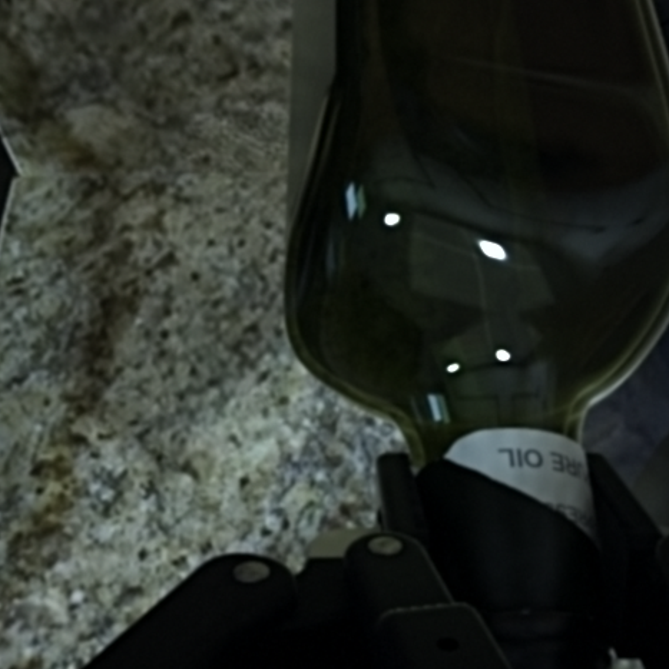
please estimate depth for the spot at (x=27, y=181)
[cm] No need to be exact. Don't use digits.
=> Fifty-eight centimetres.
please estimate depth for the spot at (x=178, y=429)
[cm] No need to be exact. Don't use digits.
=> Forty-seven centimetres.
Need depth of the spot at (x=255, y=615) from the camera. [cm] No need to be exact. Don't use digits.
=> Eleven centimetres.
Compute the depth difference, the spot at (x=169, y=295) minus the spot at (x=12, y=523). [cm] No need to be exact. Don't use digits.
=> Eight centimetres.
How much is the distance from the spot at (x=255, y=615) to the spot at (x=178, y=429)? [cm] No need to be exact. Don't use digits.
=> Thirty-eight centimetres.
